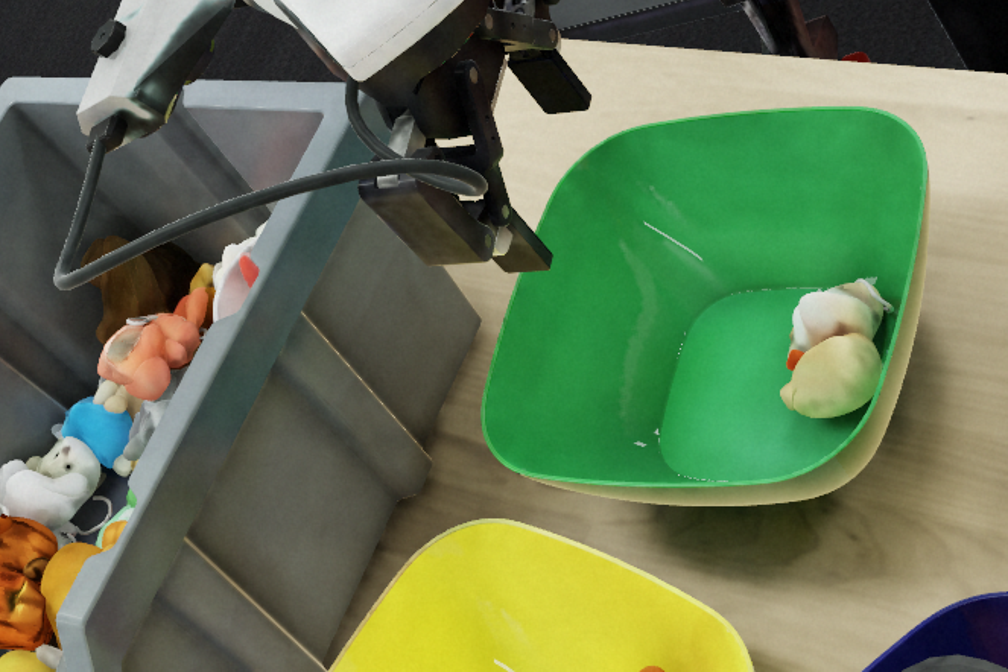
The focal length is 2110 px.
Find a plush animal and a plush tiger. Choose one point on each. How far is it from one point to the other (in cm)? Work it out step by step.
Plush animal: pixel (838, 315), depth ≈ 93.4 cm
Plush tiger: pixel (12, 611), depth ≈ 105.9 cm
Difference across the image ≈ 42.2 cm
Depth difference = 105.9 − 93.4 = 12.5 cm
Straight-line distance = √(difference across the image² + depth difference²) = √(42.2² + 12.5²) = 44.0 cm
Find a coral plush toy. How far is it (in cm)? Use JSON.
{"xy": [137, 348], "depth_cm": 110.8}
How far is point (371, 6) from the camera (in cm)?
68.9
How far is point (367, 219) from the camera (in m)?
1.02
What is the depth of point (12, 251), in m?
1.15
